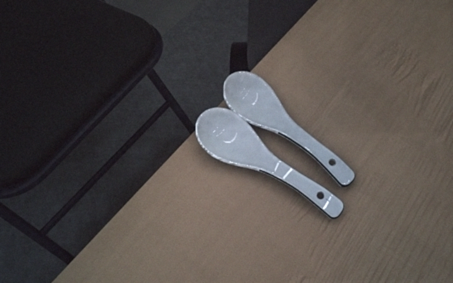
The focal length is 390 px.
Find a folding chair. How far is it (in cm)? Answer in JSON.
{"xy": [69, 69], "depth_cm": 61.9}
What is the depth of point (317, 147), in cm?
31.4
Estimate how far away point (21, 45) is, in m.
0.656
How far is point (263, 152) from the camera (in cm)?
31.9
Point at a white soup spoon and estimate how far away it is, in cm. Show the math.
Position in the image: (226, 144)
Opposite edges: (199, 116), (336, 218)
Apparent size = √((336 − 199)² + (218 − 116)²) = 171 px
True size ≈ 13.5 cm
Distance = focal length × true size / apparent size = 390 × 13.5 / 171 = 30.8 cm
